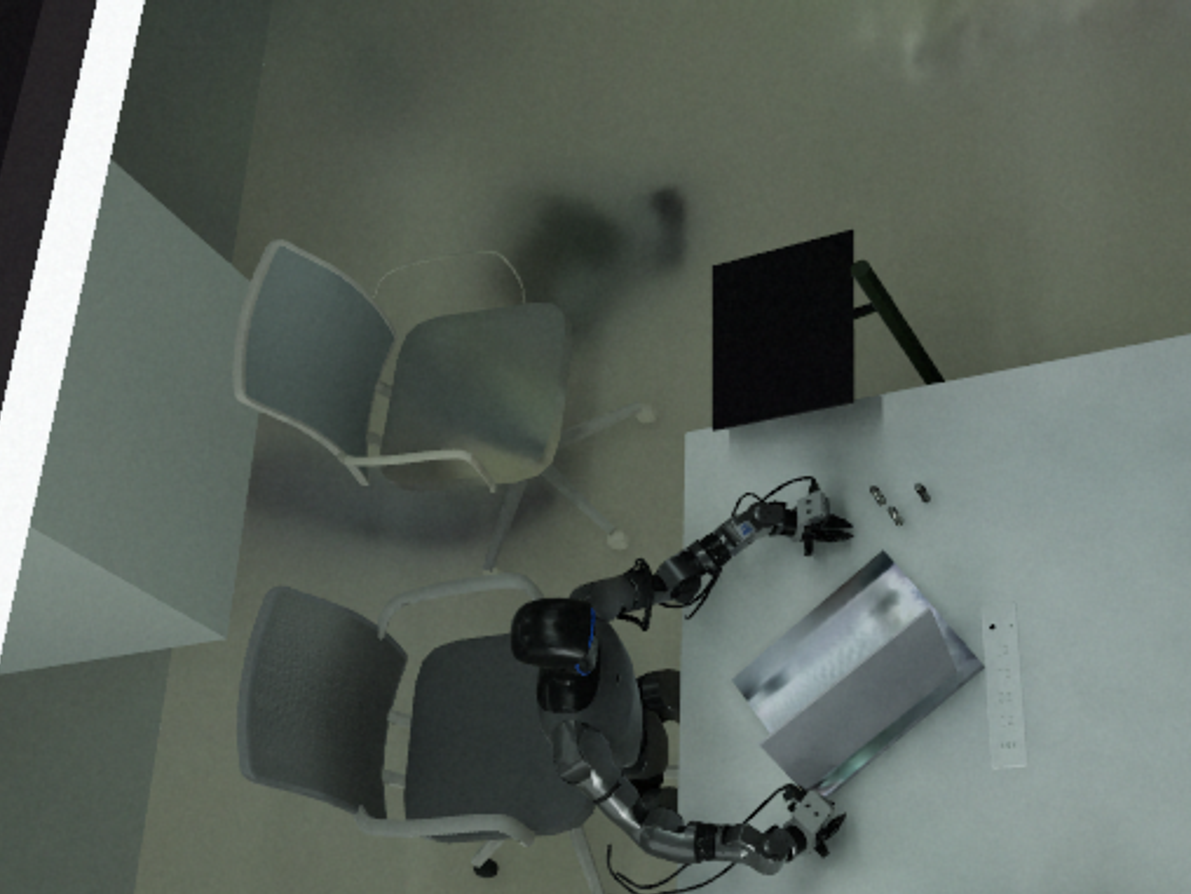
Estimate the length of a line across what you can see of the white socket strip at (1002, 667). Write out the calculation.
True size ≈ 29.1 cm
Opposite edges: (999, 603), (1009, 767)
Size in pixels = √((1009 - 999)² + (767 - 603)²) = 164 px
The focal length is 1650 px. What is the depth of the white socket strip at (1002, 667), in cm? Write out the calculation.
Distance from the camera = focal length · true size / size in pixels = 1650 · 29.1 / 164 = 292.8 cm
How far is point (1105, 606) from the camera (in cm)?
278.0
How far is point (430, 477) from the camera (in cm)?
384.3
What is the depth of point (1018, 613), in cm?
283.7
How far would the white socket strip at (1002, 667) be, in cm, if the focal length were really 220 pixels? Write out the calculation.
Distance from the camera = focal length · true size / size in pixels = 220 · 29.1 / 164 = 39.0 cm
